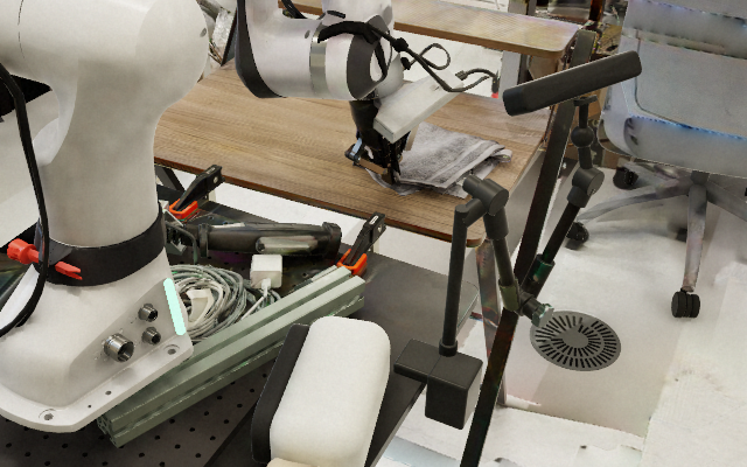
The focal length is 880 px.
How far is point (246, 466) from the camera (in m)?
0.879
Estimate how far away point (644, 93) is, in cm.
211.4
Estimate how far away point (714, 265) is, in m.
2.380
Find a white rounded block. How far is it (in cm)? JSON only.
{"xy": [343, 375], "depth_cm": 85.9}
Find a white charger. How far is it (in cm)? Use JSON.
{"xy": [262, 269], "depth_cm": 106.5}
